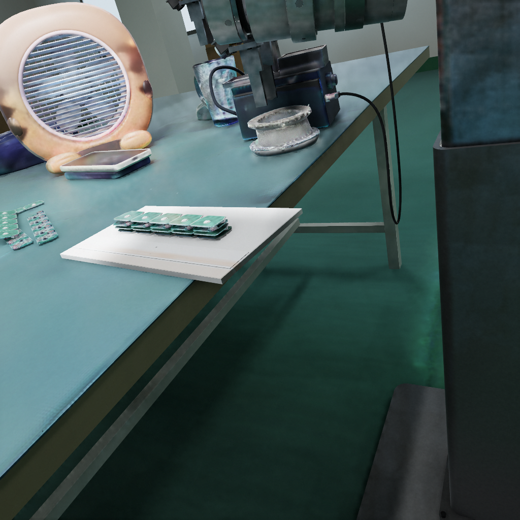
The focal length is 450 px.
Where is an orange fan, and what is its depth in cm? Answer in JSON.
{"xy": [32, 26], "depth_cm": 78.1}
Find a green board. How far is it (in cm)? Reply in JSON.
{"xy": [41, 221], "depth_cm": 60.8}
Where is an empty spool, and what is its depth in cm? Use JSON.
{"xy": [289, 120], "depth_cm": 62.2}
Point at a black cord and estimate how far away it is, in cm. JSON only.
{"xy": [375, 107], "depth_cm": 67.0}
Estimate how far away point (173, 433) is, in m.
1.225
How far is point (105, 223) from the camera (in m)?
0.547
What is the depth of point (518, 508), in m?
0.760
